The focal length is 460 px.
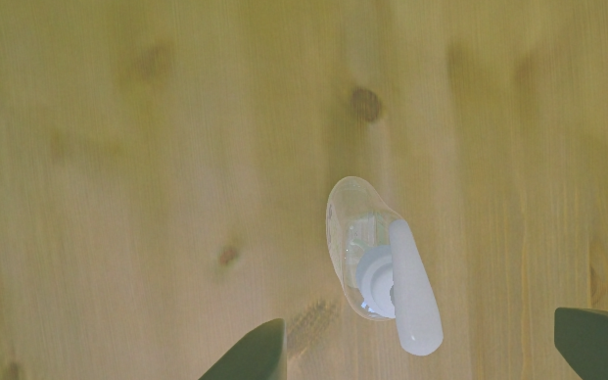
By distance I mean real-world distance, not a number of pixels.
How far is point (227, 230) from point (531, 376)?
0.25 m

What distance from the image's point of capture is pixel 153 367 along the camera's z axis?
1.116 feet

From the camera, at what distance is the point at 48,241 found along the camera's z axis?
33.1cm

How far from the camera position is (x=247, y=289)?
336mm

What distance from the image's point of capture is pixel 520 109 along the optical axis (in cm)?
32.9

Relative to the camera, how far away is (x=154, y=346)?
0.34 meters

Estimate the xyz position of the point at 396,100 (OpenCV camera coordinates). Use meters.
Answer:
(0.066, -0.064, 0.327)

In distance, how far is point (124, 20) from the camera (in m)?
0.32

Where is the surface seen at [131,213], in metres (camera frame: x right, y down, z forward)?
(-0.125, 0.017, 0.330)

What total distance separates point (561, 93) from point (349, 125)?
0.506ft

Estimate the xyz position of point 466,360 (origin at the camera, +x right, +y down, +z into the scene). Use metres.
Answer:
(0.122, 0.128, 0.344)

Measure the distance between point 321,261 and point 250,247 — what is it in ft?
0.17

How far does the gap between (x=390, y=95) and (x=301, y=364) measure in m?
0.21

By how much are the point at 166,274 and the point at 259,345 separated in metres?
0.24

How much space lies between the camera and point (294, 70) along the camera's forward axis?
324mm

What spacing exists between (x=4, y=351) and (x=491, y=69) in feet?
1.35

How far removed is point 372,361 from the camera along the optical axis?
34.3 centimetres

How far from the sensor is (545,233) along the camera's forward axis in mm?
337
